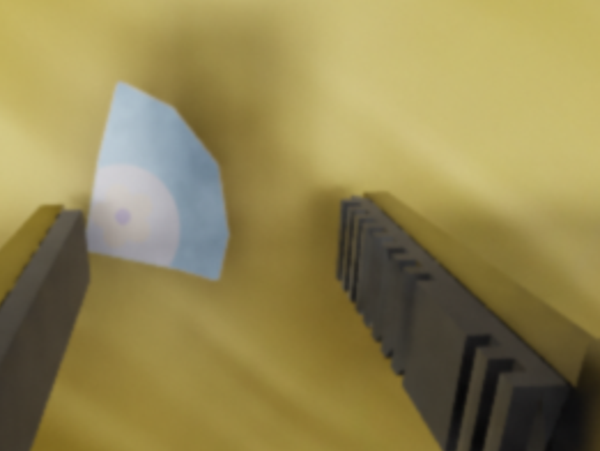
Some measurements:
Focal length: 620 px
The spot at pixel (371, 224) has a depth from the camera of 8 cm.
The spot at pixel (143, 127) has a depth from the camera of 11 cm.
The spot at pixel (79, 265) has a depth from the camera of 8 cm.
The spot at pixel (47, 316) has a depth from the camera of 6 cm.
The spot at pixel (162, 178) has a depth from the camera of 11 cm.
